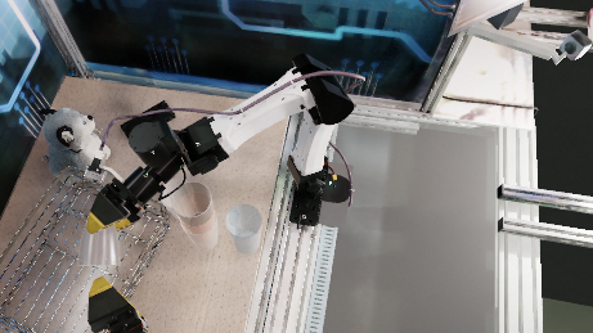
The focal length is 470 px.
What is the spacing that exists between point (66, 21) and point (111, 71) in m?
0.208

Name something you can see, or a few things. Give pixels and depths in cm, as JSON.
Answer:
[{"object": "blue clear cup", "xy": [239, 221], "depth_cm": 110.0}]

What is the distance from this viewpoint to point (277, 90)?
809 mm

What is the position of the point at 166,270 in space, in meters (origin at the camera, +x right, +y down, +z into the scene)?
(-0.319, 0.255, 1.091)

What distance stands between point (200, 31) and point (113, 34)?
0.265 metres

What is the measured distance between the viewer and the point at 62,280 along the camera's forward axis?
40.73 inches

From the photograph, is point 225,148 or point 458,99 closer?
point 225,148

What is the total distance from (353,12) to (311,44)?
0.142 m

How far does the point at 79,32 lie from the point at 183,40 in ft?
1.050

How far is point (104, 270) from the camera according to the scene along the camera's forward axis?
108.1 centimetres

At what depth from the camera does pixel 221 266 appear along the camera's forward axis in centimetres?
110.4

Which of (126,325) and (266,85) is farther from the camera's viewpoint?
(266,85)

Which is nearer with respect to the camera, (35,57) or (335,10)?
(335,10)

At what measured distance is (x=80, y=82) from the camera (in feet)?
4.470

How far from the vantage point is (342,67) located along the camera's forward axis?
4.224 feet

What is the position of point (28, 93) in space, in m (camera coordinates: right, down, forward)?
(-0.736, -0.203, 1.209)

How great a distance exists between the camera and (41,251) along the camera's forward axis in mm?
1065

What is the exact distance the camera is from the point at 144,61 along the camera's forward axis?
4.510 ft
